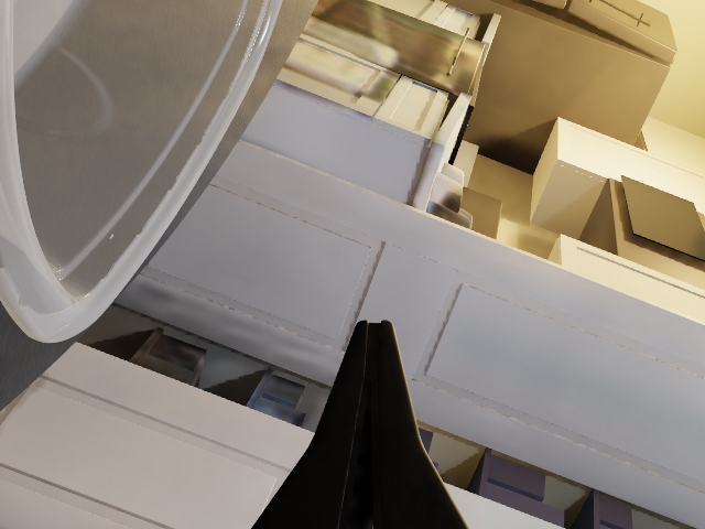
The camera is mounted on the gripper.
Must the end effector translate rightward to align with point (11, 322)? Return a boolean.
False
Is point (55, 345) on the left or right of the gripper as seen in the photo?
Left
State the lateral offset of point (6, 355) with respect to the gripper tips. Answer in cm. Round it. Spell it out.
Left: fifteen centimetres
Quick check: fingertips to point (6, 355), along the approach axis, how far? Answer in cm. Round it. Spell it out.
Fourteen centimetres
Camera-to-point (55, 345) range? Answer in cm. Round it. Spell it out.
Thirty-nine centimetres
